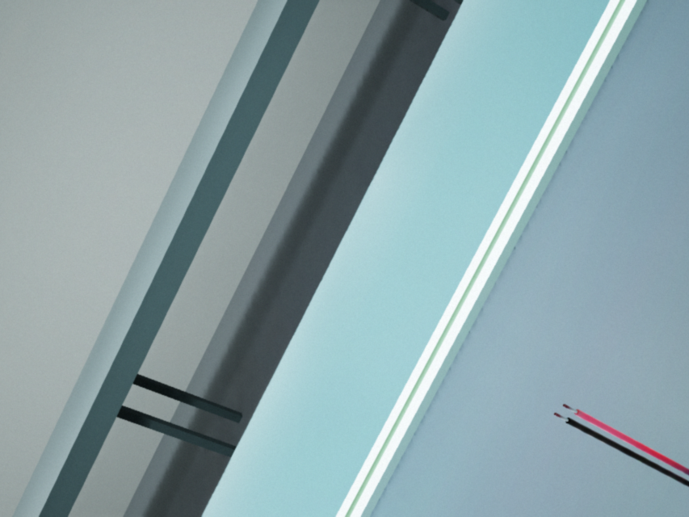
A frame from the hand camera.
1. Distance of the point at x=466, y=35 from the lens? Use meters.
The point at x=466, y=35 sits about 0.862 m away.
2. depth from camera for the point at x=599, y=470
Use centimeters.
The depth is 41.0 cm.
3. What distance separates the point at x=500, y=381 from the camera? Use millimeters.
526 mm from the camera.
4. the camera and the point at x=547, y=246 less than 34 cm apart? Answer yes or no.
No.
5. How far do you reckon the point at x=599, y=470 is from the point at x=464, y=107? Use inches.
Approximately 18.0 in.
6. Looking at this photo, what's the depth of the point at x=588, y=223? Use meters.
It's about 0.513 m away.
